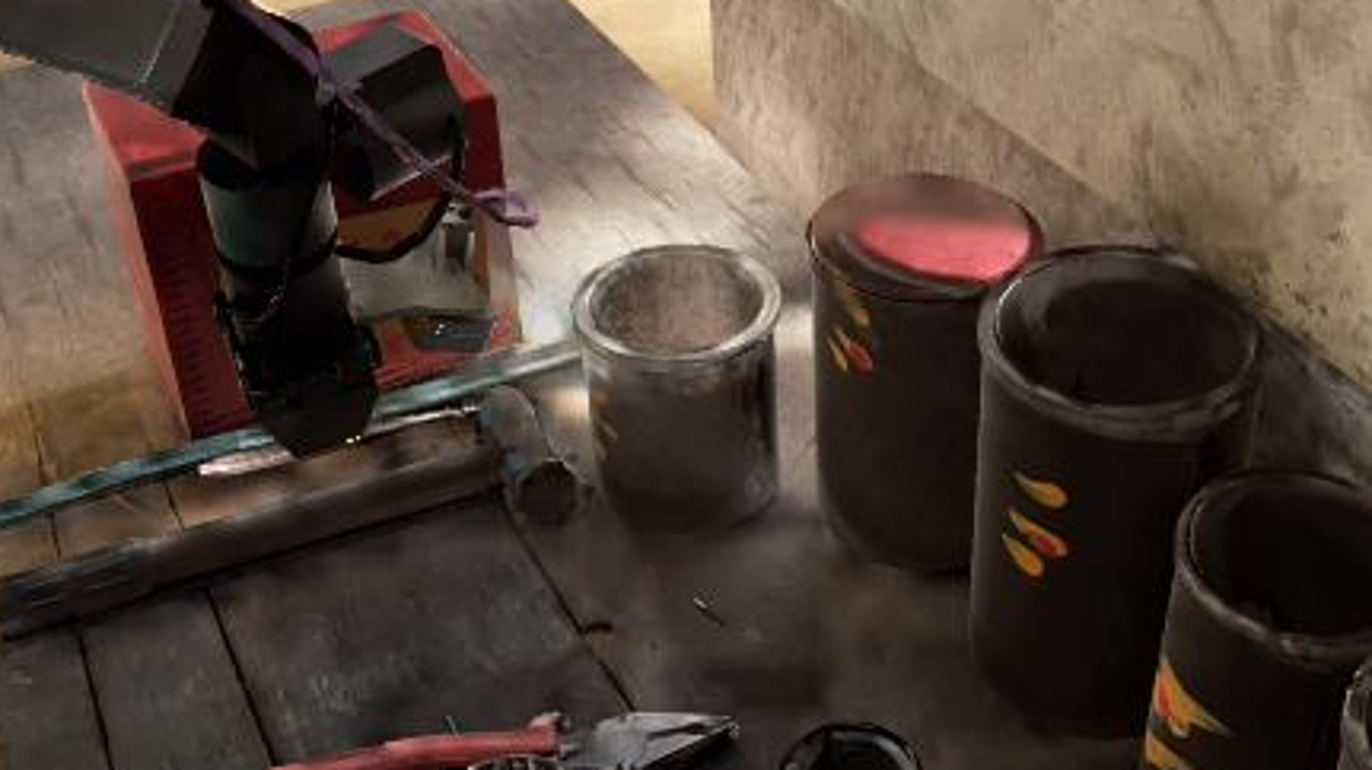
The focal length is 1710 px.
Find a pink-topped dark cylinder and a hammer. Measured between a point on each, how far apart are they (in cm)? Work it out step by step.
Pink-topped dark cylinder: pixel (940, 227), depth: about 80.8 cm
Hammer: pixel (558, 488), depth: about 87.3 cm
Gap across the image: about 23.4 cm
Depth gap = 87.3 - 80.8 = 6.5 cm
Distance = sqrt(gap across the image^2 + depth gap^2) = sqrt(23.4^2 + 6.5^2) = 24.3 cm
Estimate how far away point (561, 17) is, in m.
1.41
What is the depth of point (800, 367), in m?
1.00
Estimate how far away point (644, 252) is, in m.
0.90
